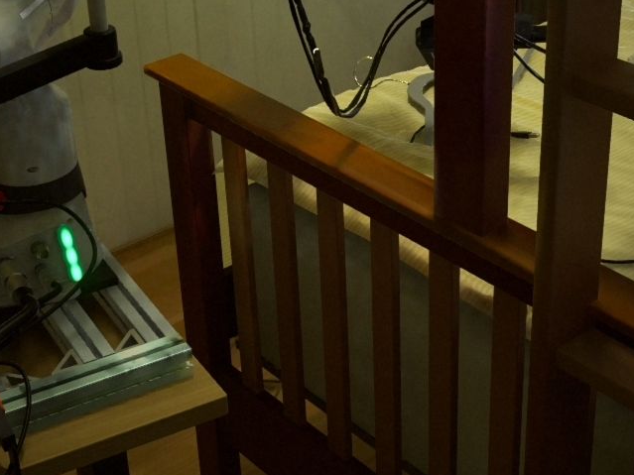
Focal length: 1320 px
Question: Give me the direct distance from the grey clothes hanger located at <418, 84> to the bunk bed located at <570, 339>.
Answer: 0.73 meters.

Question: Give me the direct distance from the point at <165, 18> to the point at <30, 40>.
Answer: 1.60 meters.

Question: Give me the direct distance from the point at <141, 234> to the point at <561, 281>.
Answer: 2.07 meters.

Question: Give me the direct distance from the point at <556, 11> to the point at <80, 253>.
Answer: 0.72 meters.

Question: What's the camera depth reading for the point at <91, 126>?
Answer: 2.96 meters.

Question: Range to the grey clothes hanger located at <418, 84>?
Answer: 1.91 meters.

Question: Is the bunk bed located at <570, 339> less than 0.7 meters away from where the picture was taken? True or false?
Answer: False.

